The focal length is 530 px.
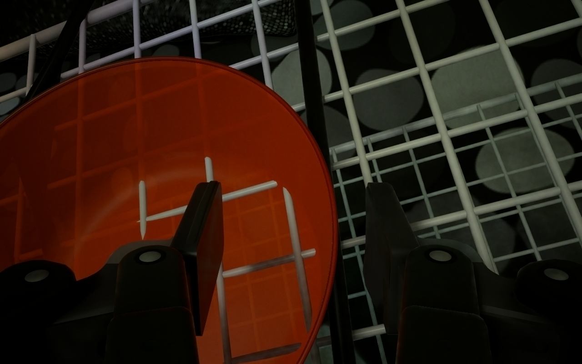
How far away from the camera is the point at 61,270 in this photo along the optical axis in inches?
3.64

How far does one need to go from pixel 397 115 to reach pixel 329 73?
0.302 ft

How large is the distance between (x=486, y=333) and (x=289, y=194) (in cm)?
10.7

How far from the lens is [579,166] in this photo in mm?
498

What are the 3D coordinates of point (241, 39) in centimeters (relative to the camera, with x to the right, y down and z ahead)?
(-6.3, -18.0, 66.6)

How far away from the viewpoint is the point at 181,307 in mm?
76

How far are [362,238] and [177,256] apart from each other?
78mm

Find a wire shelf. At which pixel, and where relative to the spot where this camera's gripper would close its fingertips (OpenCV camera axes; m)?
(402, 10), offset (0.039, -0.071, 0.046)

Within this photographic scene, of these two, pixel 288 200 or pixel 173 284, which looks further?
pixel 288 200

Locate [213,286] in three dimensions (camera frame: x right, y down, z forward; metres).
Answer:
(-0.019, 0.025, 0.127)

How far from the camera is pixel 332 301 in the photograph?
0.152 m

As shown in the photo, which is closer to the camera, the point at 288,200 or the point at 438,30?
the point at 288,200

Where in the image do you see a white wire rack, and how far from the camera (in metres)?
(550, 246), 0.324 metres

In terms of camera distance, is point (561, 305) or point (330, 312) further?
point (330, 312)

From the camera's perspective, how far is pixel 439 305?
0.082 metres

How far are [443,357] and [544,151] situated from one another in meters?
0.111

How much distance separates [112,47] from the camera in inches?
27.93

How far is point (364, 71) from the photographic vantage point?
0.591 meters

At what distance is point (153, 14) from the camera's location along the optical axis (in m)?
0.643
